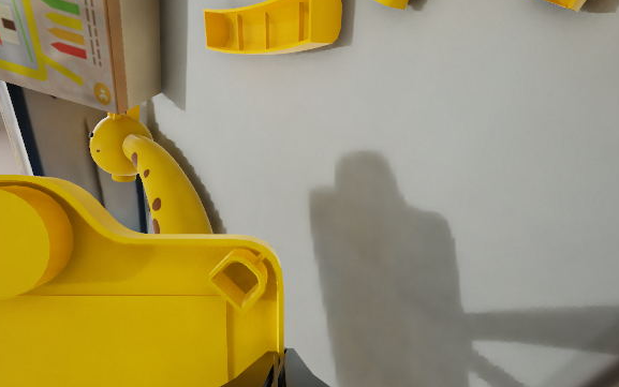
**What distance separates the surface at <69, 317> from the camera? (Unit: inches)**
4.3

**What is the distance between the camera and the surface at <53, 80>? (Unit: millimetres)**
245

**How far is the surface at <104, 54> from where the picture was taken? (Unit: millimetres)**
226

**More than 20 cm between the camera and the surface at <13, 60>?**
yes

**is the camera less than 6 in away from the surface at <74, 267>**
yes

